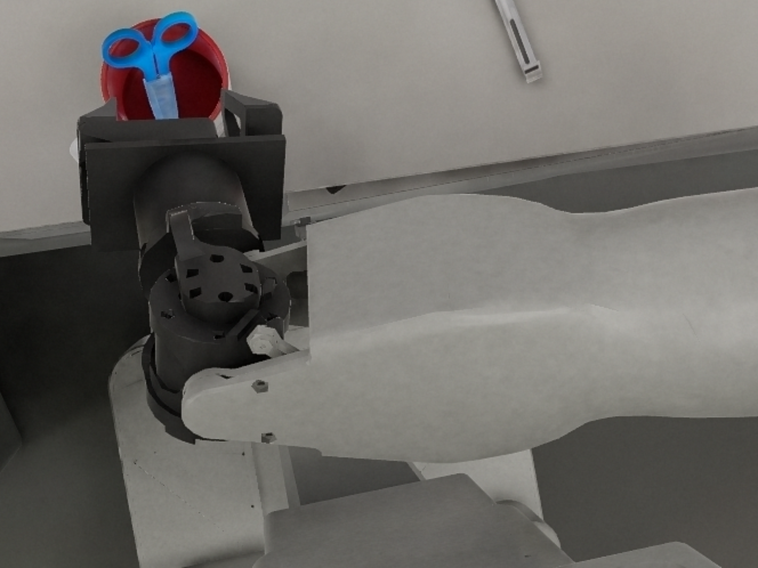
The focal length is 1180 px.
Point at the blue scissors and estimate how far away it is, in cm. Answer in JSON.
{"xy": [162, 47], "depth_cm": 74.3}
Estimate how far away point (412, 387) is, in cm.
49.4
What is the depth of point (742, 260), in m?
0.495
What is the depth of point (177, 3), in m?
0.843
